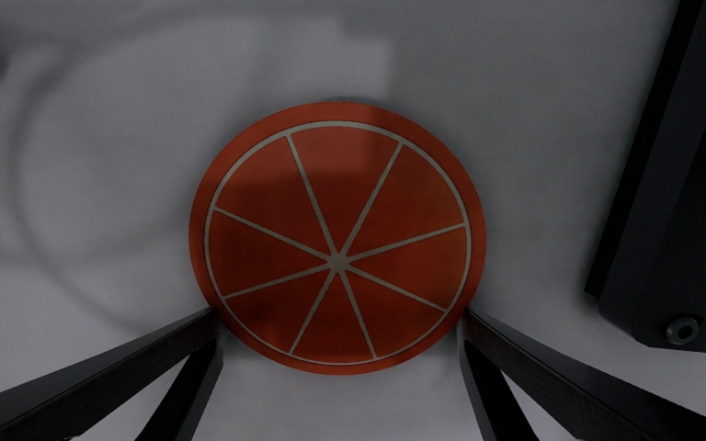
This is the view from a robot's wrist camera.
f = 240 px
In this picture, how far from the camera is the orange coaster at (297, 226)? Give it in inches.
The depth is 3 inches.

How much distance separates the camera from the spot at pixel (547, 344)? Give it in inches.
About 4 inches.

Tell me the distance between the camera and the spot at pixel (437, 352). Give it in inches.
Looks like 4 inches.

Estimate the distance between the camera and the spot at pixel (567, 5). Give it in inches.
About 3 inches.

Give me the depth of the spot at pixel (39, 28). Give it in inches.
Around 3 inches.

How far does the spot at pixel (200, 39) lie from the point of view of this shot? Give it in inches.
Around 3 inches.

